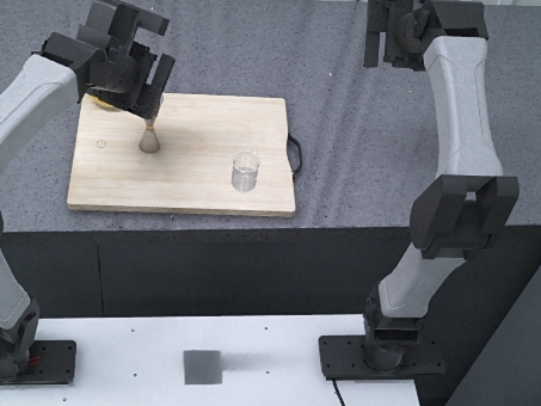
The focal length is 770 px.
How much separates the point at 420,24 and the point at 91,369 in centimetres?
71.2

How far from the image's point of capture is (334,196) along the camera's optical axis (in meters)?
1.344

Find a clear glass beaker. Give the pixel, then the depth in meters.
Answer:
(245, 168), 1.302 meters

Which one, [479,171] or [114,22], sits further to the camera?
[114,22]

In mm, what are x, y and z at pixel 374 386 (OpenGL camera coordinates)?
(166, -293, -1241)

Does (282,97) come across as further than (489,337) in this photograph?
No

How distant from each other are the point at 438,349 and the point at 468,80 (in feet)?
1.697

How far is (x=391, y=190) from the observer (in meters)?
1.369

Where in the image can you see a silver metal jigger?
[151,143]

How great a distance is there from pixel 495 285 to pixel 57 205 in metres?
0.867

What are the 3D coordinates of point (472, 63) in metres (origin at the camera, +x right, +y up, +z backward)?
(0.240, 0.166, -0.928)

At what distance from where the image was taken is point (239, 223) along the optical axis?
4.200 feet

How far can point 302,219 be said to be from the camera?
4.275 feet

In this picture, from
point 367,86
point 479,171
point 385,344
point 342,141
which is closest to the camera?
point 479,171

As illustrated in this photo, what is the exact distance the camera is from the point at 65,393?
3.826 feet

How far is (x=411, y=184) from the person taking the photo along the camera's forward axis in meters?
1.384

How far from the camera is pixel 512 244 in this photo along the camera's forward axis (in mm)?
1446

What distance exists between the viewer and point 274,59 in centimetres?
155.9

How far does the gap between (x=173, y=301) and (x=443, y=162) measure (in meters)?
0.723
